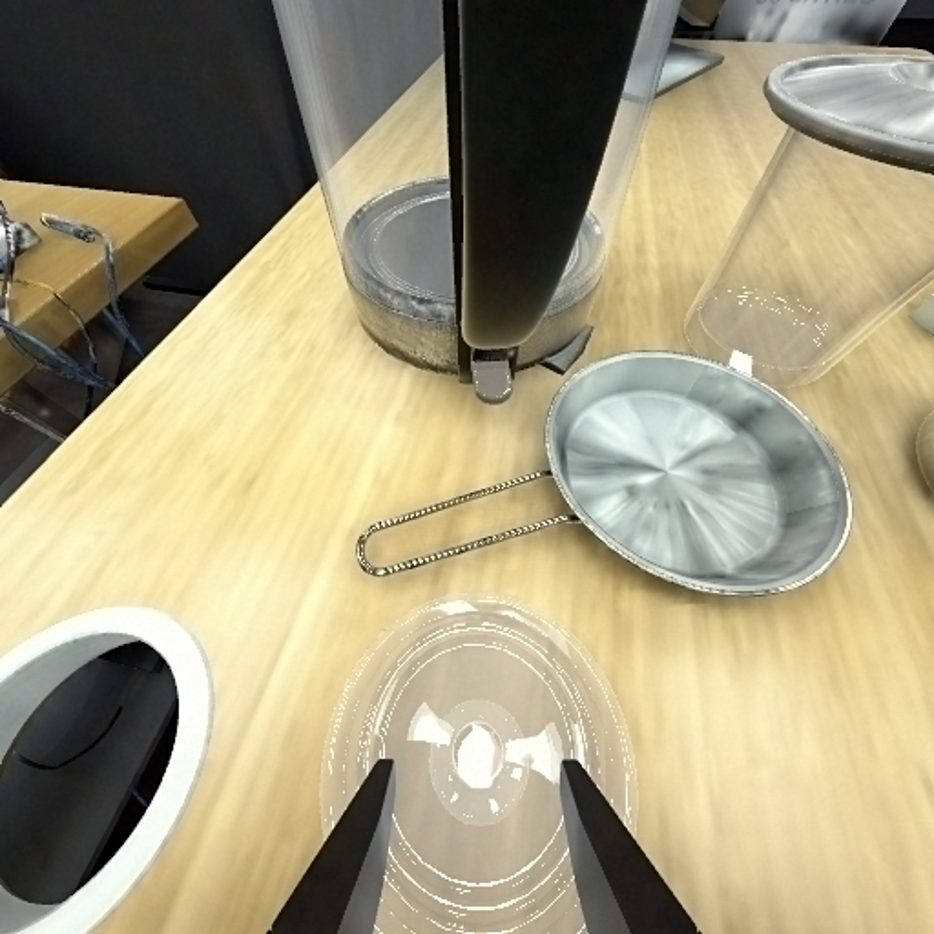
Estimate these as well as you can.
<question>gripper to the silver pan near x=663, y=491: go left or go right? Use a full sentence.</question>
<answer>To line up with the silver pan near x=663, y=491, the gripper must shift right.</answer>
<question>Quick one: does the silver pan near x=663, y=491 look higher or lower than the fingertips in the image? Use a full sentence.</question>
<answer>The silver pan near x=663, y=491 is higher in the image.</answer>
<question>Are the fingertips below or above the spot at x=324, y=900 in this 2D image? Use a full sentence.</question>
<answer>In the 2D image, the fingertips are above the spot at x=324, y=900.</answer>
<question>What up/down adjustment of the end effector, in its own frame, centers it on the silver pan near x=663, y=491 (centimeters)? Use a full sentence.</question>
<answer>The gripper's vertical error to the silver pan near x=663, y=491, expressed in its own frame, is 4.8cm up.</answer>
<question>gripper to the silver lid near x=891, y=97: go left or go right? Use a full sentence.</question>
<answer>To line up with the silver lid near x=891, y=97, the gripper must shift right.</answer>
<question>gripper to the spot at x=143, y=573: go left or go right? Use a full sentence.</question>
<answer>To line up with the spot at x=143, y=573, the gripper must shift left.</answer>
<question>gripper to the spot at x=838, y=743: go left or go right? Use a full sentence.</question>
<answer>To line up with the spot at x=838, y=743, the gripper must shift right.</answer>
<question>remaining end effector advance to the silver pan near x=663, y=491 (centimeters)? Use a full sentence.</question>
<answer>The approach depth from the fingertips to the silver pan near x=663, y=491 is about 8.8cm.</answer>
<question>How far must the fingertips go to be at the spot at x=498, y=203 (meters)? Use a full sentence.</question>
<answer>The straight-line distance between the gripper tips and the spot at x=498, y=203 is 0.135m.</answer>
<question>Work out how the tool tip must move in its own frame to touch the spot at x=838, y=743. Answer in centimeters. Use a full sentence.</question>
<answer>Measured from the fingertips in the gripper's frame, the spot at x=838, y=743 lies 11.9cm right, 1.9cm down and 2.5cm forward.</answer>
